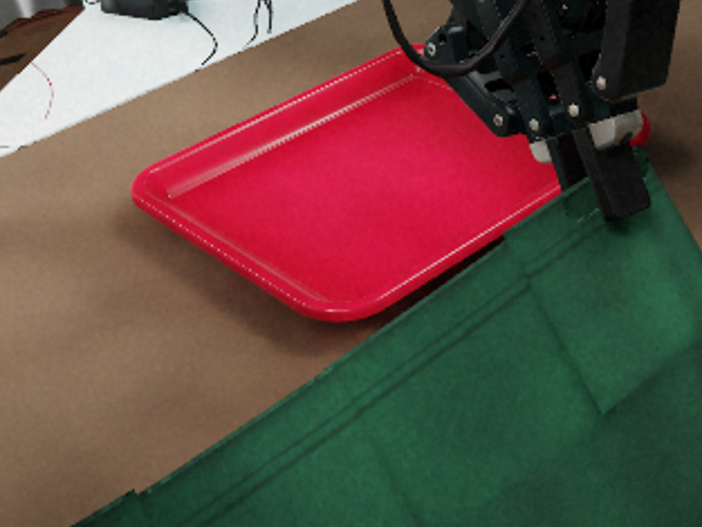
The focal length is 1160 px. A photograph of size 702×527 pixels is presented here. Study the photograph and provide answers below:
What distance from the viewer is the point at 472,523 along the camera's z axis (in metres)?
0.425

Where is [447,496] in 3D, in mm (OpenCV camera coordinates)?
(33, 81, 422)

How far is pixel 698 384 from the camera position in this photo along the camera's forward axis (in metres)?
0.487

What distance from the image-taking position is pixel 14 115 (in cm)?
109.3

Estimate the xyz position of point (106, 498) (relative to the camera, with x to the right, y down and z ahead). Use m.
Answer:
(-0.138, 0.131, 0.659)

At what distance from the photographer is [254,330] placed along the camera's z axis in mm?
771

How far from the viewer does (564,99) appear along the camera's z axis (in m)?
0.453

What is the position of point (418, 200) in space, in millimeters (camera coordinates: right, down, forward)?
(49, -48, 875)

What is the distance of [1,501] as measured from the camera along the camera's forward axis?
0.665 metres

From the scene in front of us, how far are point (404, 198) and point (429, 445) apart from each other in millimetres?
472

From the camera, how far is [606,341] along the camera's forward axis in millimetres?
456

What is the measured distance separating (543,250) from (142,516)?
184mm

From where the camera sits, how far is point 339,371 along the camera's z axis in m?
0.410

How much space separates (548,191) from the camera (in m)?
0.824
